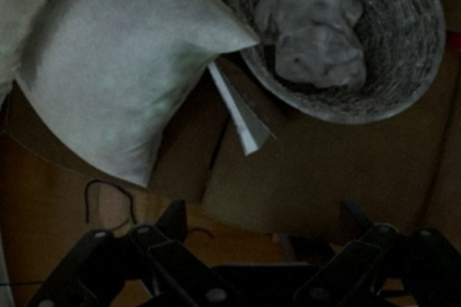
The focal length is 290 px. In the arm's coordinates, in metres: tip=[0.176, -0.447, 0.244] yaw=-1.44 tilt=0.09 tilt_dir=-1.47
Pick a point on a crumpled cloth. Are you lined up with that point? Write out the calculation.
Crumpled cloth: pixel (290, 6)
Spot straight below the gripper: (245, 145)
Offset right in the image ≈ 0.072 m
Offset up in the image ≈ 0.206 m
Image right, in the arm's axes = (cos(yaw), sin(yaw)) = (cos(-1.44), sin(-1.44)) = (0.130, -0.991)
Image up, in the arm's axes = (-sin(yaw), cos(yaw)) = (0.991, 0.130)
Move = offset right · image right + offset up · image up = 0.072 · (0.130, -0.991) + 0.206 · (0.991, 0.130) = (0.214, -0.045) m
Target = tip + move = (0.176, -0.447) + (0.214, -0.045) = (0.390, -0.492) m
Length of the move = √(0.214² + (-0.045)²) = 0.219 m
Lined up (within 0.02 m)? 0.219 ≥ 0.02, so no
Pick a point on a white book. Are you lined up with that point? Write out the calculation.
White book: pixel (240, 115)
Spot straight below the gripper: (245, 145)
Offset right in the image ≈ -0.006 m
Offset up in the image ≈ 0.040 m
Image right, in the arm's axes = (cos(yaw), sin(yaw)) = (cos(-1.44), sin(-1.44)) = (0.130, -0.991)
Image up, in the arm's axes = (-sin(yaw), cos(yaw)) = (0.991, 0.130)
Move = offset right · image right + offset up · image up = -0.006 · (0.130, -0.991) + 0.040 · (0.991, 0.130) = (0.039, 0.011) m
Target = tip + move = (0.176, -0.447) + (0.039, 0.011) = (0.215, -0.436) m
Length of the move = √(0.039² + 0.011²) = 0.041 m
Lined up (within 0.02 m)? 0.041 ≥ 0.02, so no
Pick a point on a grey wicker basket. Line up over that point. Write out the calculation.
Grey wicker basket: pixel (378, 104)
Spot straight below the gripper: (245, 145)
Offset right in the image ≈ 0.176 m
Offset up in the image ≈ 0.059 m
Image right, in the arm's axes = (cos(yaw), sin(yaw)) = (cos(-1.44), sin(-1.44)) = (0.130, -0.991)
Image up, in the arm's axes = (-sin(yaw), cos(yaw)) = (0.991, 0.130)
Move = offset right · image right + offset up · image up = 0.176 · (0.130, -0.991) + 0.059 · (0.991, 0.130) = (0.081, -0.167) m
Target = tip + move = (0.176, -0.447) + (0.081, -0.167) = (0.257, -0.614) m
Length of the move = √(0.081² + (-0.167)²) = 0.186 m
Already lined up (within 0.02 m)? 0.186 ≥ 0.02, so no
